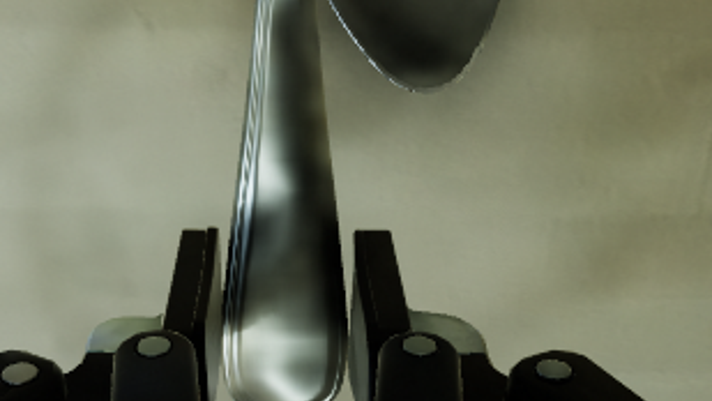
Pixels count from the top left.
- the silver utensil @ (273,190) camera range (inches): 7
- the spot at (240,254) distance from the spot at (256,104) (inches): 1
- nearest to cam (the spot at (450,3)|the spot at (240,254)): spot at (240,254)
- the spot at (208,367) range from camera (inches): 7
- estimated depth of the spot at (296,44) (inches): 7
- camera range to the spot at (256,104) (inches): 7
